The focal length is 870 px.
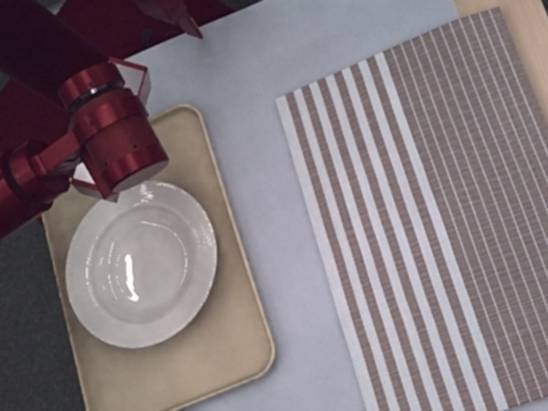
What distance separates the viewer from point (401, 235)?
3.348ft

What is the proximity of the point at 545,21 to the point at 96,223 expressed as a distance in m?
0.616

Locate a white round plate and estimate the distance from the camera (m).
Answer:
[122,292], 1.123 m

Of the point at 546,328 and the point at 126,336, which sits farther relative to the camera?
the point at 126,336

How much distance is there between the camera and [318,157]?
1.084 metres

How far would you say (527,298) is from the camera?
3.118 ft

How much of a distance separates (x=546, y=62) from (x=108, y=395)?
0.677 m

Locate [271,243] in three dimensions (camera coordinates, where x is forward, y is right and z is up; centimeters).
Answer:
(108.1, -0.4, -4.7)

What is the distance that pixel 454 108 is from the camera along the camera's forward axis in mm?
1035

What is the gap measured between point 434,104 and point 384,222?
15.5 cm

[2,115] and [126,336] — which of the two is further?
[2,115]

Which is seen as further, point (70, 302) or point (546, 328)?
point (70, 302)

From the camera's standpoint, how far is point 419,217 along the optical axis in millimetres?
1018

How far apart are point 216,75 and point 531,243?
1.546ft

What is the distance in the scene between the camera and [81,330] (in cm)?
114.1

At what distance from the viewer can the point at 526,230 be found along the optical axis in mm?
969

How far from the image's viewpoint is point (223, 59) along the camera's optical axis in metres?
1.173

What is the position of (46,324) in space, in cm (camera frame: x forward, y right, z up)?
(194.1, -50.7, -26.6)
